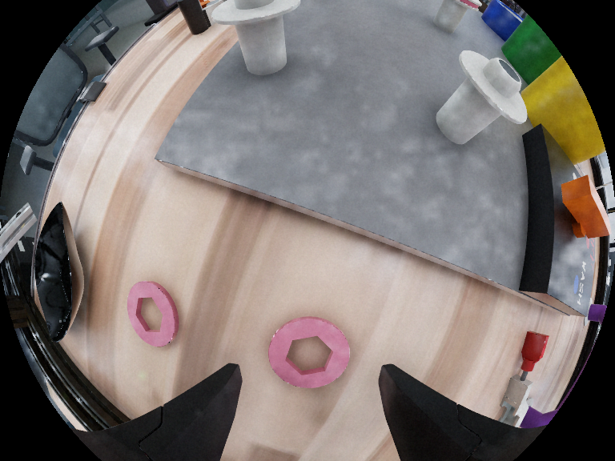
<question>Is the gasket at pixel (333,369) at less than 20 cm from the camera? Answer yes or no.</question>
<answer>Yes</answer>
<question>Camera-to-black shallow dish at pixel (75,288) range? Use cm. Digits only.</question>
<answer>7.2</answer>
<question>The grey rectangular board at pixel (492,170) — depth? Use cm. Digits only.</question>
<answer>8.6</answer>
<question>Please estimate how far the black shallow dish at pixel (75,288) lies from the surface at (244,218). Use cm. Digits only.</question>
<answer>12.5</answer>
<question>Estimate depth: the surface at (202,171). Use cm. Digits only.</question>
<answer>8.4</answer>
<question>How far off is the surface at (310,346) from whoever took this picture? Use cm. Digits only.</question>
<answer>8.9</answer>
